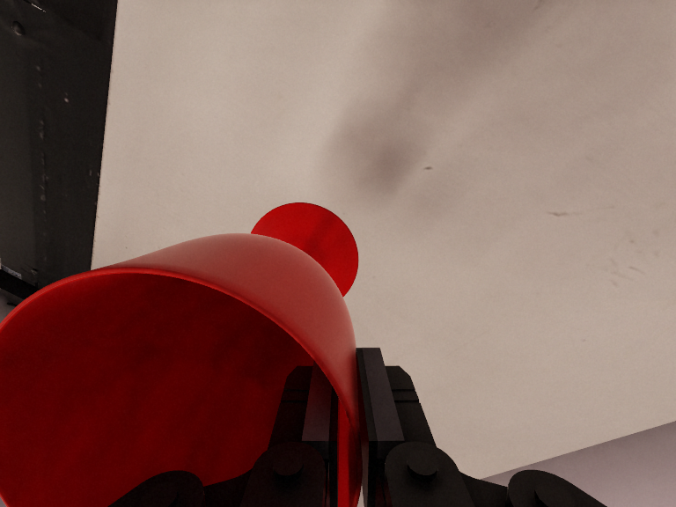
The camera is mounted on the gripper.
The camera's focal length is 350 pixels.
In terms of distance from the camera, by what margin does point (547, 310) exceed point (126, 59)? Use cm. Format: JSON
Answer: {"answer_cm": 6.3}
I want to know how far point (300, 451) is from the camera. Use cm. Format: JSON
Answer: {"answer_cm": 6.1}
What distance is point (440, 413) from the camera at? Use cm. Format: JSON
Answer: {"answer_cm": 51.2}
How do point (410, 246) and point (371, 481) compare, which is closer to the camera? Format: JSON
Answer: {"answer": "point (371, 481)"}
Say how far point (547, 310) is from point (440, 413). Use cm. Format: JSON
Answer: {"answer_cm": 24.2}
